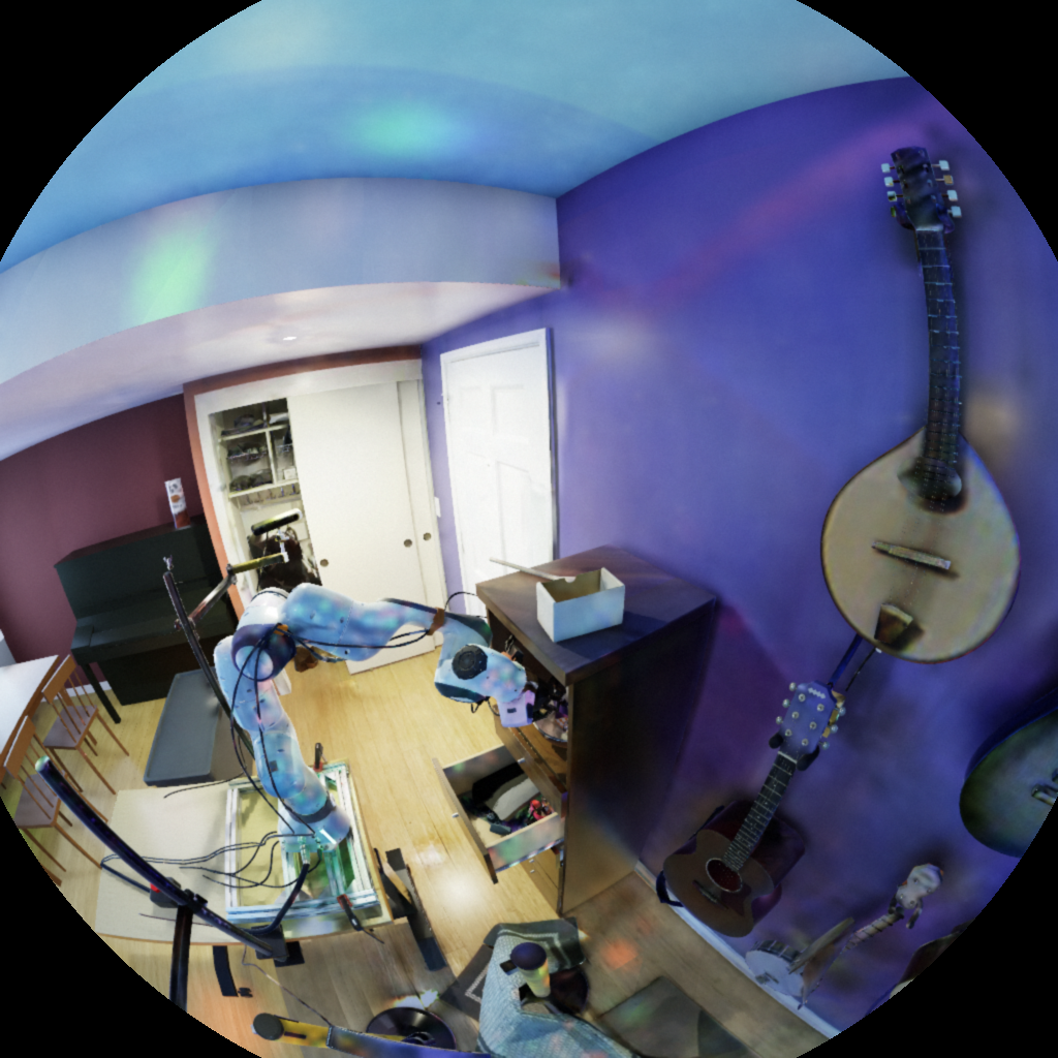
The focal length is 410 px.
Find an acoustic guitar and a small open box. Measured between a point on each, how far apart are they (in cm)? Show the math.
Acoustic guitar: pixel (757, 846), depth ≈ 62.4 cm
Small open box: pixel (562, 615), depth ≈ 69.1 cm
Difference across the image ≈ 73.5 cm
Depth difference = 69.1 - 62.4 = 6.7 cm
Total distance = √(difference across the image² + depth difference²) = √(73.5² + 6.7²) = 73.8 cm
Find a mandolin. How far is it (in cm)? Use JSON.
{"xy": [933, 512], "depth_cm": 34.5}
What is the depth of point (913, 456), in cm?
35.8
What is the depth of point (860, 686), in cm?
54.0
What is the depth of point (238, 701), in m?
0.586
